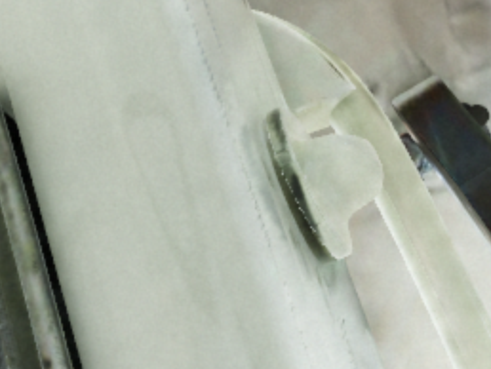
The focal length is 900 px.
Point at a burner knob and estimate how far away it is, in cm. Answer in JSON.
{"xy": [343, 162], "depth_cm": 27.5}
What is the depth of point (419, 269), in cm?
35.0
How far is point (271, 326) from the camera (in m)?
0.205
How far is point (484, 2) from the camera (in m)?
1.250
